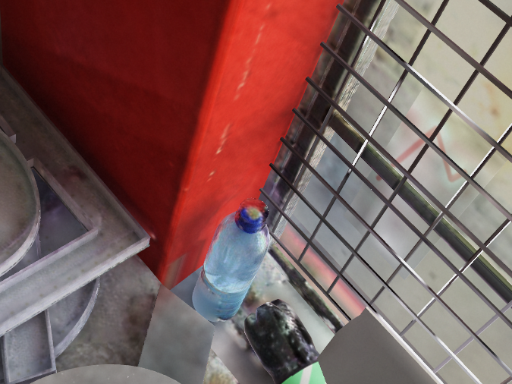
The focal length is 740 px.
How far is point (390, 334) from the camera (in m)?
0.666
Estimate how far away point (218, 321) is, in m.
0.892
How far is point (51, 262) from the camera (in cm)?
76.2
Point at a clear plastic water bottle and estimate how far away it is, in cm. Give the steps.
Pixel: (246, 250)
Edge pixels: (205, 258), (253, 279)
Size in the image = √((253 − 205)² + (279 − 258)²) = 52 px
True size ≈ 5.8 cm
Depth = focal length × true size / size in the image = 740 × 5.8 / 52 = 82.5 cm
